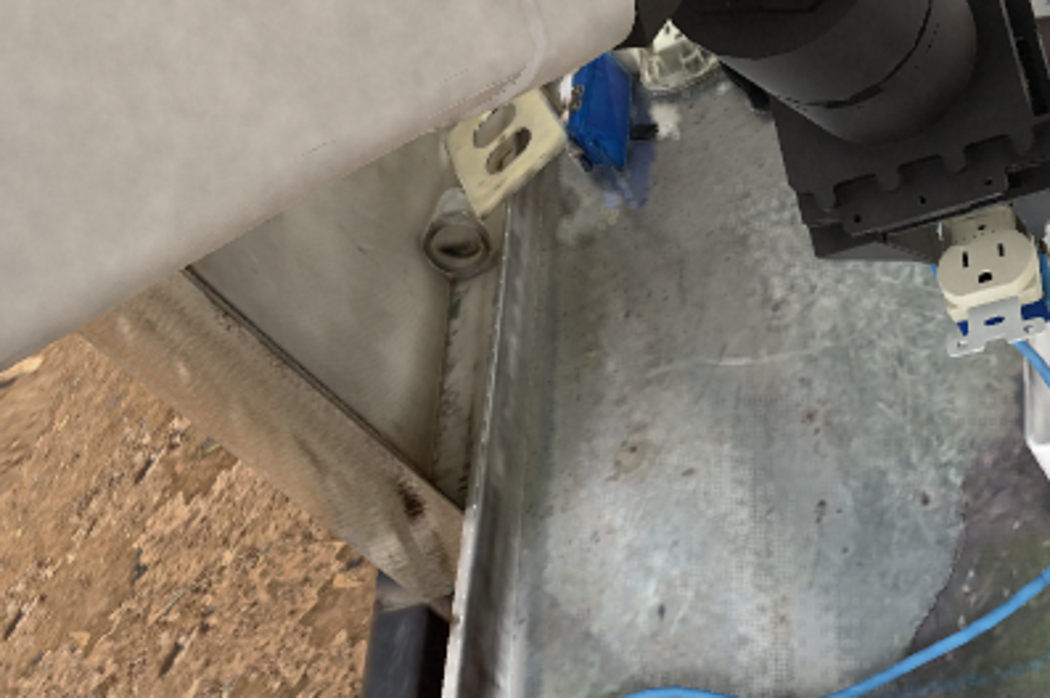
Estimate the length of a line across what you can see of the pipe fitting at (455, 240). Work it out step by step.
True span ~ 4.1 cm
Opposite edges: (439, 208), (470, 270)
Apparent span = sqrt((470 - 439)**2 + (270 - 208)**2) = 69 px
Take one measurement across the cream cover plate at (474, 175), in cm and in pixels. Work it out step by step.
True span ~ 7.3 cm
Opposite edges: (460, 180), (555, 112)
Apparent span = sqrt((555 - 460)**2 + (180 - 112)**2) = 117 px
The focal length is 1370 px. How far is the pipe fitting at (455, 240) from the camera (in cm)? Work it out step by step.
Depth = focal length * true span / apparent span = 1370 * 4.1 / 69 = 81.4 cm
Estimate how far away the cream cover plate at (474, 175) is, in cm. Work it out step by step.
Depth = focal length * true span / apparent span = 1370 * 7.3 / 117 = 85.5 cm
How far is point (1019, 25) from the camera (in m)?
0.416
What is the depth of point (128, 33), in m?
0.178
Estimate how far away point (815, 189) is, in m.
0.411
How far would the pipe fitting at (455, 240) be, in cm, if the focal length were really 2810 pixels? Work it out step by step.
Depth = focal length * true span / apparent span = 2810 * 4.1 / 69 = 167.0 cm
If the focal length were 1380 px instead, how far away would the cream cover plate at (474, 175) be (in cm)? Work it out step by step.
Depth = focal length * true span / apparent span = 1380 * 7.3 / 117 = 86.1 cm
